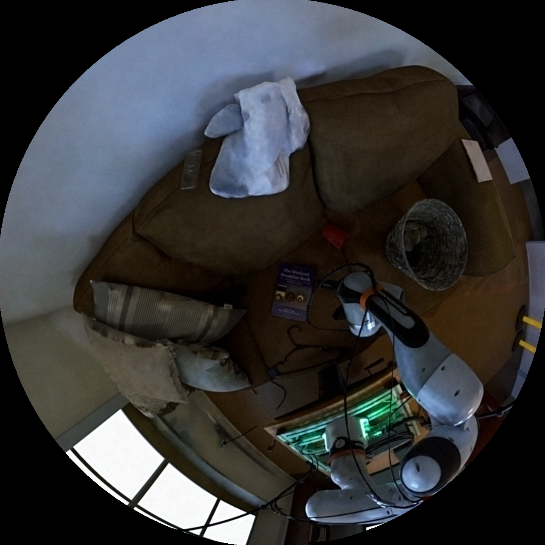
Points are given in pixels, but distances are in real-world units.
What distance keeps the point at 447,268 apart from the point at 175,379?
1079 millimetres

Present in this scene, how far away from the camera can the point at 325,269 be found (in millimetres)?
772

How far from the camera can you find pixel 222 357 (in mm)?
582

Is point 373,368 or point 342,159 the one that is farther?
point 373,368

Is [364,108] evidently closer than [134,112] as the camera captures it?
No

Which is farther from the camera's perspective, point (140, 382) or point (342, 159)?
point (140, 382)

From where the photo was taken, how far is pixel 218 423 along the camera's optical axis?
1.407 metres

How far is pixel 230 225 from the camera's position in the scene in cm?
49.5

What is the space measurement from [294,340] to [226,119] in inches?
32.98

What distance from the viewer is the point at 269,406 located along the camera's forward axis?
1.410 meters

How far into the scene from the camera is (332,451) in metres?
0.387

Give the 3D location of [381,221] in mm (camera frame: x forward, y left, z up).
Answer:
(691, -460, 217)

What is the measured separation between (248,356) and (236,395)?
939 millimetres

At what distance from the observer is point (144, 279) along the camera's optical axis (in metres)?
0.575

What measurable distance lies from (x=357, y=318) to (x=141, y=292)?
0.681 meters

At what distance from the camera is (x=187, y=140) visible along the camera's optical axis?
44.8cm

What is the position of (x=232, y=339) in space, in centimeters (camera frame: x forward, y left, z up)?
(87.2, 19.6, -32.5)
